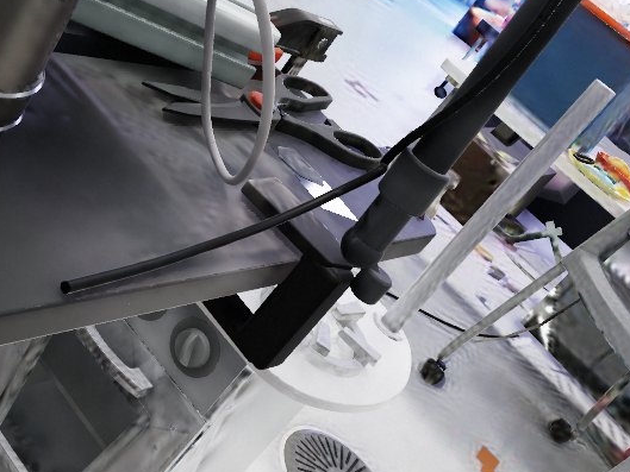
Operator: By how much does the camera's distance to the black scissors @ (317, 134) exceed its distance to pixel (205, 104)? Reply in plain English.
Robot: The difference in camera distance, the black scissors @ (317, 134) minus pixel (205, 104), is 0.124 metres.
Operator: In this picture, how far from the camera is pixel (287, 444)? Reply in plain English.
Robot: In camera coordinates, pixel (287, 444) has a depth of 1.549 metres.
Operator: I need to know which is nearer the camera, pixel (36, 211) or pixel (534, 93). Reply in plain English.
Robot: Of pixel (36, 211) and pixel (534, 93), the camera is closer to pixel (36, 211).
